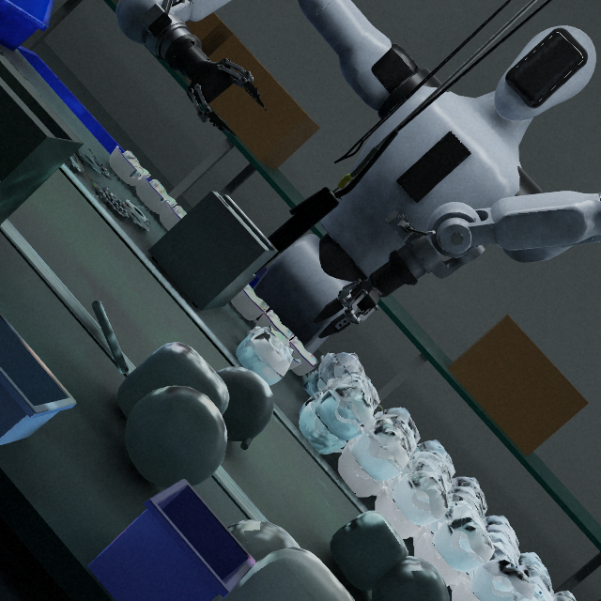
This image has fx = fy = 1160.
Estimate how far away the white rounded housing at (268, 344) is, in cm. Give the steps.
Actual size ≈ 8.6 cm
Edge pixels: (253, 329), (290, 366)
Size in pixels = √((290 - 253)² + (366 - 329)²) = 52 px
Depth = focal length × actual size / size in pixels = 1160 × 8.6 / 52 = 191.8 cm
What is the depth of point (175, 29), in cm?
196.5
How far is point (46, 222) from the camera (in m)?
1.52
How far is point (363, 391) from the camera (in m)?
1.86
